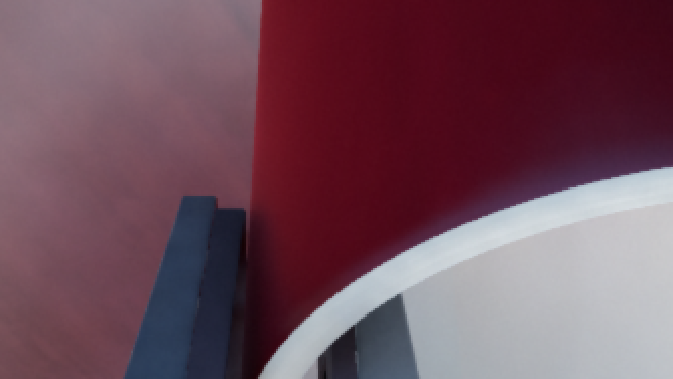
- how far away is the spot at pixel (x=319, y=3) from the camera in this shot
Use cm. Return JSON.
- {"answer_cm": 11}
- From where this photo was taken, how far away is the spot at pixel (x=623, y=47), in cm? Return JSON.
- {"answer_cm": 9}
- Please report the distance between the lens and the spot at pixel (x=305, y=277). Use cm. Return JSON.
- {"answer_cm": 10}
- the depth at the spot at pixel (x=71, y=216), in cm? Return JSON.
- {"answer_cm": 40}
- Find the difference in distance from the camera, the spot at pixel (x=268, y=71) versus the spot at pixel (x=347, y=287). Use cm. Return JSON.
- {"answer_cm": 3}
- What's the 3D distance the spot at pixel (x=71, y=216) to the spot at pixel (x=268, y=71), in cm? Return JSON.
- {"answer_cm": 29}
